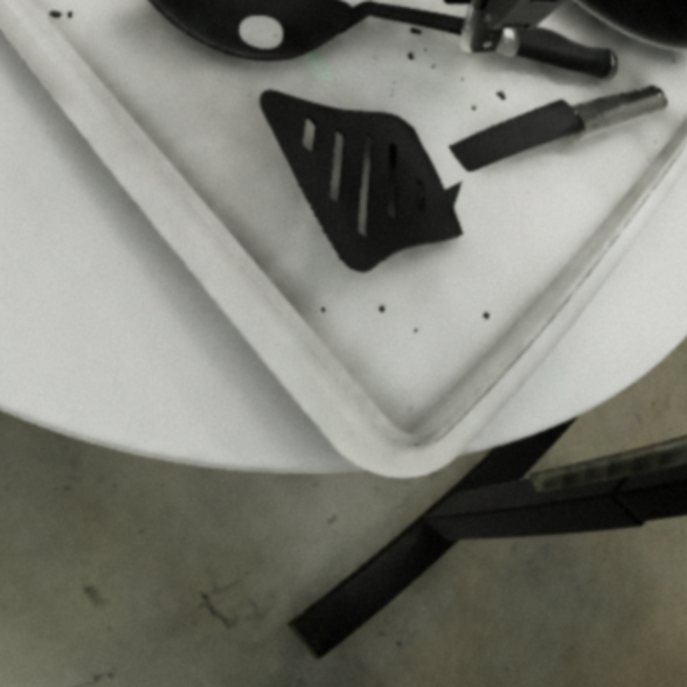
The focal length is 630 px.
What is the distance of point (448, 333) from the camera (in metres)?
0.279

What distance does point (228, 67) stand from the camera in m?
0.284

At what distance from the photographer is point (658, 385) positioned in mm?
1230

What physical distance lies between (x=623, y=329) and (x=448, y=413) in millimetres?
141

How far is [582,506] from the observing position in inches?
23.46

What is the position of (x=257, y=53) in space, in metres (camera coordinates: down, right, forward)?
(-0.146, -0.042, 0.289)

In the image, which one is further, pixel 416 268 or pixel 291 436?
pixel 416 268

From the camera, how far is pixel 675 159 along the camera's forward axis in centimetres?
33.9

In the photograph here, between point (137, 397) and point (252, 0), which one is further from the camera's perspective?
point (252, 0)

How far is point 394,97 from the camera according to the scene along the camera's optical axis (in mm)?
311

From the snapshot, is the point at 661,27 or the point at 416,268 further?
the point at 661,27

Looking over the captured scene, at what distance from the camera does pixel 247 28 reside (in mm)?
295

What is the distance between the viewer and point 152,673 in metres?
0.809

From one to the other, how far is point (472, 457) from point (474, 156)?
0.816 meters

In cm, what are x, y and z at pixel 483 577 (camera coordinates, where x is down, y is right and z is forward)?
(40.1, 23.9, 100.1)

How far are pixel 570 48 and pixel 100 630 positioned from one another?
2.972 feet

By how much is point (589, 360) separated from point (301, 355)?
16.3cm
